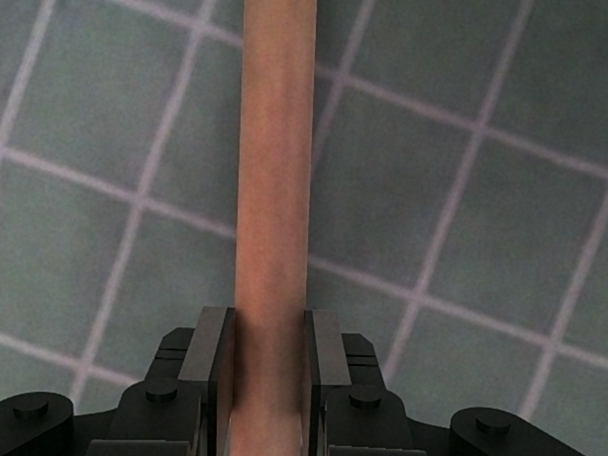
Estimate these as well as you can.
Could you estimate how far pixel (565, 113) is from the camera?
a. 10.4 cm
b. 18.8 cm
b.
In this photo, does pixel (28, 370) lie less than 30 cm from the point the shot was taken from?
a. Yes
b. No
a.
Need depth of pixel (72, 280) from the camera.
a. 124.1 cm
b. 18.7 cm
c. 35.1 cm
d. 66.0 cm
b.
